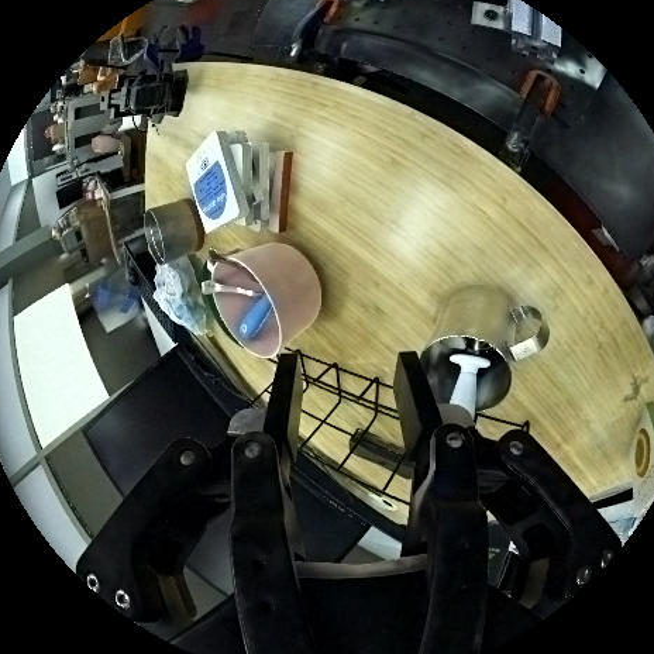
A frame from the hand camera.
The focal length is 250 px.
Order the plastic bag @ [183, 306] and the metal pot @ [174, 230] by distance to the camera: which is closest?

The metal pot, by the look of it.

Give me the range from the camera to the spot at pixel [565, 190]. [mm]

Approximately 468 millimeters.

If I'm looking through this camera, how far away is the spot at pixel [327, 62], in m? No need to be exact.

0.20 meters, roughly.

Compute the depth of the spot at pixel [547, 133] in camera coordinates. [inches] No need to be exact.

Around 4 inches.

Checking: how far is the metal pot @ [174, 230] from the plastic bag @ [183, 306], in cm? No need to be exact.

Estimated: 18 centimeters.

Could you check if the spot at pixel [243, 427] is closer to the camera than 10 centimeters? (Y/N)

Y.

